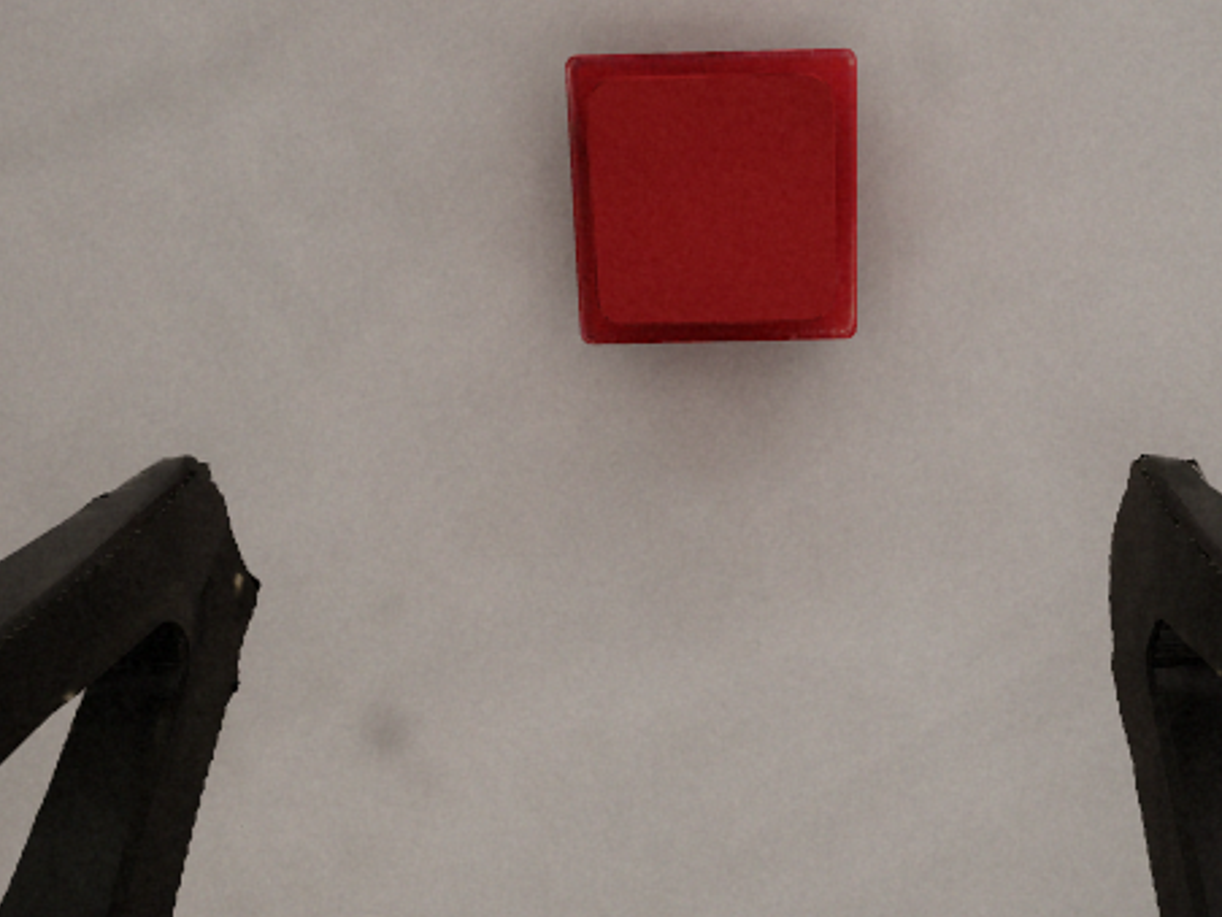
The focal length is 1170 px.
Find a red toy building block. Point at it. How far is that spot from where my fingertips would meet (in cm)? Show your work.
Where the fingertips would meet: at (674, 509), depth ≈ 10.4 cm
Red toy building block: at (698, 185), depth ≈ 12.4 cm
Ahead = object depth - fingertip depth = 12.4 - 10.4 = 2.0 cm
Right of the fingertips ≈ 0.1 cm
Down from the fingertips ≈ -3.3 cm
Distance = √(ahead² + right² + down²) = √(2.0² + 0.1² + (-3.3)²) = 3.9 cm
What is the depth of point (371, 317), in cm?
16.9
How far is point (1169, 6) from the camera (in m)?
0.158
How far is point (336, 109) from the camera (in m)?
0.162
